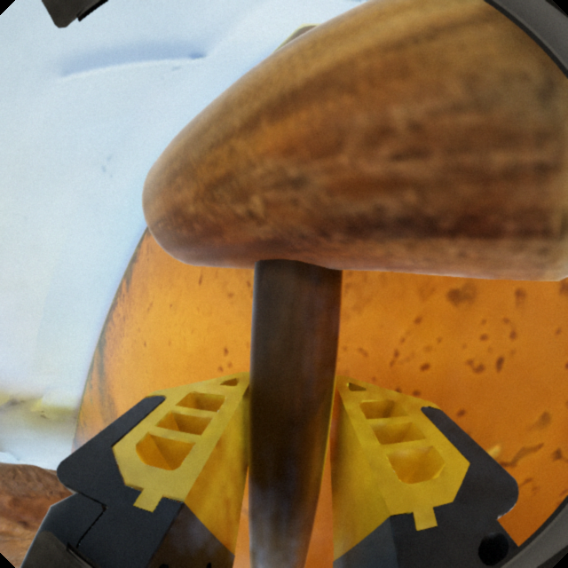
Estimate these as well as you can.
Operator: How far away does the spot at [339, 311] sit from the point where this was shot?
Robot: Close to 0.07 m.
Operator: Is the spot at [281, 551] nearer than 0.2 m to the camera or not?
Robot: Yep
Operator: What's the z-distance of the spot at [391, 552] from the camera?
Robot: About 0.02 m from the camera.
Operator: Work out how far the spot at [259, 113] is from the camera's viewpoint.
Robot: Estimated at 0.04 m.
